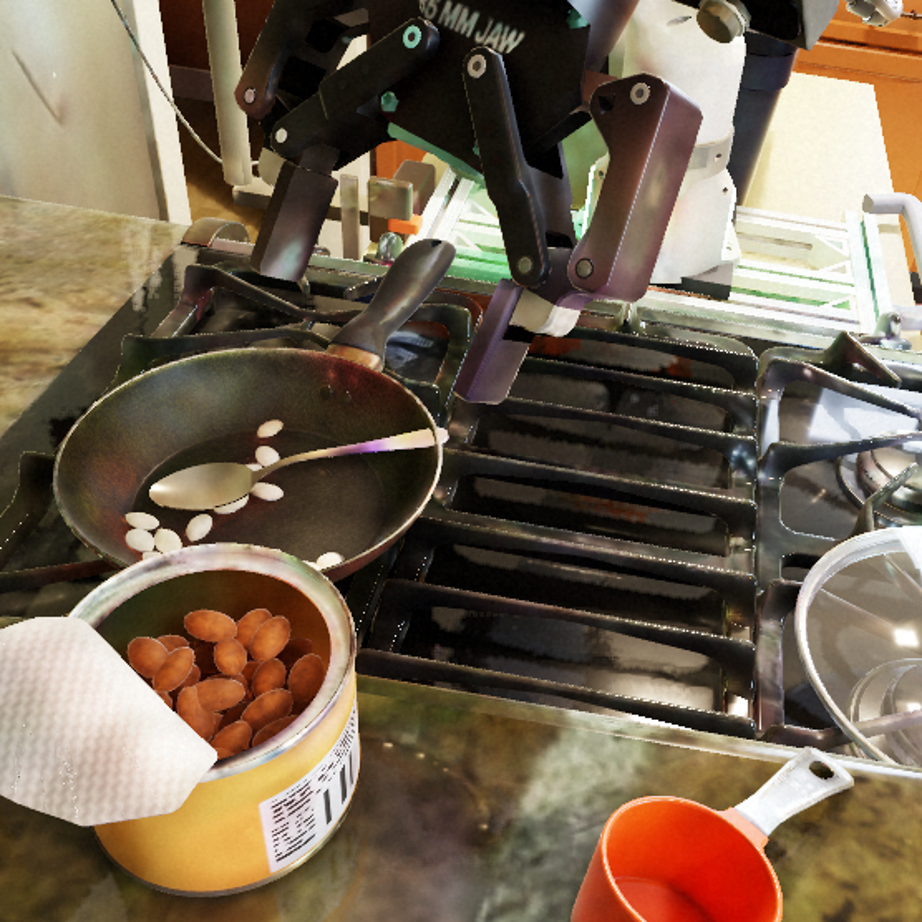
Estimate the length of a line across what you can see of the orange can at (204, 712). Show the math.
Real span ≈ 10.5 cm
Edge pixels: (41, 616), (353, 799)
Span in pixels = √((353 − 41)² + (799 − 616)²) = 362 px
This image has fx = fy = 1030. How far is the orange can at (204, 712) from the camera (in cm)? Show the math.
Distance = focal length × real span / span in pixels = 1030 × 10.5 / 362 = 29.9 cm
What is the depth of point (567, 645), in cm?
60.4
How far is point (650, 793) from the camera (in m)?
0.344
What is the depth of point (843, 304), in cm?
108.2
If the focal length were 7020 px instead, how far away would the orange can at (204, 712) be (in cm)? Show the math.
Distance = focal length × real span / span in pixels = 7020 × 10.5 / 362 = 203.6 cm
